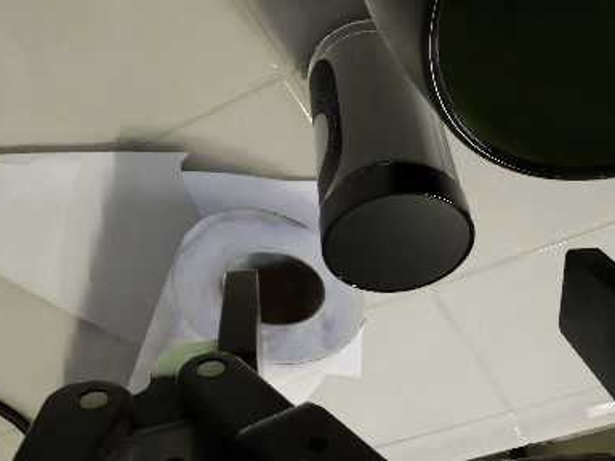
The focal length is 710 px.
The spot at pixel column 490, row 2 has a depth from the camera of 0.22 m.
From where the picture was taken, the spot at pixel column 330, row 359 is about 0.29 m away.
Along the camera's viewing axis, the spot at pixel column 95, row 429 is 0.10 m out.
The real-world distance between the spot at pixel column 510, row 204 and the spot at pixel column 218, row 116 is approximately 0.14 m.
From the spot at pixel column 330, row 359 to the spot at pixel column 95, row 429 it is 0.19 m.
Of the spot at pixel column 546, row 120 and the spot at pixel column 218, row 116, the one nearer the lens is the spot at pixel column 546, row 120.
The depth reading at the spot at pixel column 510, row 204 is 0.33 m.
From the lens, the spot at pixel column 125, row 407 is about 0.11 m away.
